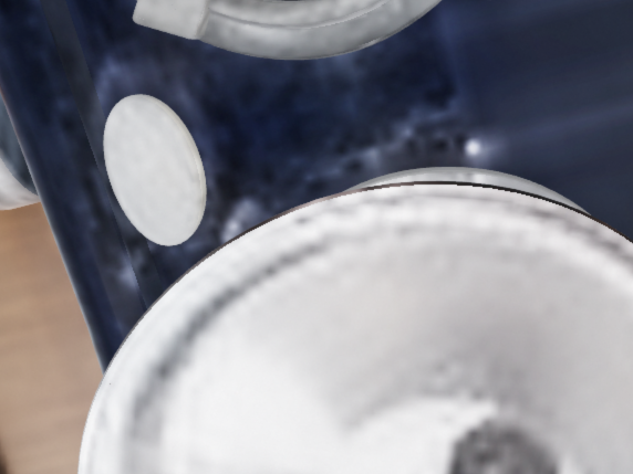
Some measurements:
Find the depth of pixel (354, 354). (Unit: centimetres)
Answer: 9.1 cm
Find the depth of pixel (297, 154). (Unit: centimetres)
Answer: 13.6 cm
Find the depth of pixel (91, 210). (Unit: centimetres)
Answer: 13.8 cm
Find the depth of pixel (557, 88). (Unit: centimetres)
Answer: 12.8 cm
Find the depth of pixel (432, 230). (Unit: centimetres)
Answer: 9.0 cm
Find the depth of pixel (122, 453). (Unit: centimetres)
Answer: 10.2 cm
